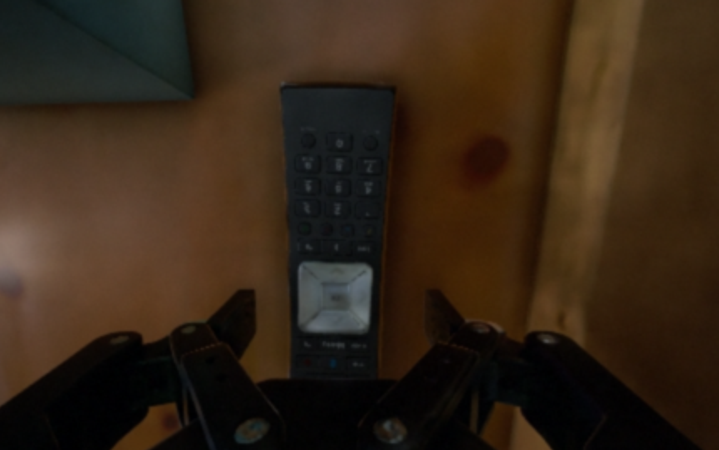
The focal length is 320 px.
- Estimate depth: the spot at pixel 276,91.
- approx. 15.9 cm
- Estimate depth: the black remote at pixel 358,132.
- approx. 13.6 cm
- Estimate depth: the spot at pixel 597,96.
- approx. 13.3 cm
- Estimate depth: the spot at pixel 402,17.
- approx. 15.3 cm
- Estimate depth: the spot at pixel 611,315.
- approx. 12.3 cm
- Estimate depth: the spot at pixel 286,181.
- approx. 14.0 cm
